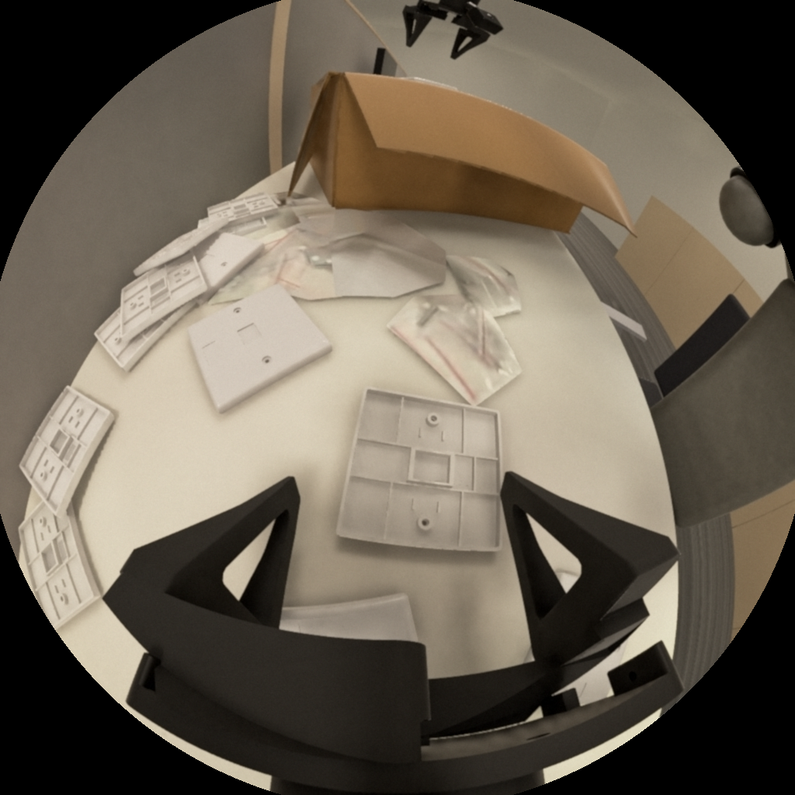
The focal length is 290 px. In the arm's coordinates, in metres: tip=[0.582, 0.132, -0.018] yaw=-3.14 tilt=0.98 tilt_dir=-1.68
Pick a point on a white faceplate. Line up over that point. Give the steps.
White faceplate: pixel (442, 477)
Going straight down, the gripper lands at: (390, 502)
Error right in the picture ≈ 0.030 m
Error up in the picture ≈ 0.015 m
Picture right, in the arm's axes = (cos(yaw), sin(yaw)) = (cos(-3.14), sin(-3.14)) = (-1.000, -0.002)
Picture up, in the arm's axes = (-sin(yaw), cos(yaw)) = (0.002, -1.000)
Move = error right × picture right + error up × picture up = 0.030 × (-1.000, -0.002) + 0.015 × (0.002, -1.000) = (-0.030, -0.015) m
Goal = tip + move = (0.582, 0.132) + (-0.030, -0.015) = (0.552, 0.117) m
Length of the move = √((-0.030)² + (-0.015)²) = 0.034 m
Already lined up (within 0.02 m)? 0.034 ≥ 0.02, so no
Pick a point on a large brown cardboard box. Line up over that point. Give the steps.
Large brown cardboard box: pixel (492, 151)
Going straight down, the gripper lands at: (390, 502)
Error right in the picture ≈ 0.085 m
Error up in the picture ≈ 0.280 m
Picture right, in the arm's axes = (cos(yaw), sin(yaw)) = (cos(-3.14), sin(-3.14)) = (-1.000, -0.002)
Picture up, in the arm's axes = (-sin(yaw), cos(yaw)) = (0.002, -1.000)
Move = error right × picture right + error up × picture up = 0.085 × (-1.000, -0.002) + 0.280 × (0.002, -1.000) = (-0.084, -0.280) m
Goal = tip + move = (0.582, 0.132) + (-0.084, -0.280) = (0.498, -0.148) m
Length of the move = √((-0.084)² + (-0.280)²) = 0.292 m
Already lined up (within 0.02 m)? 0.292 ≥ 0.02, so no
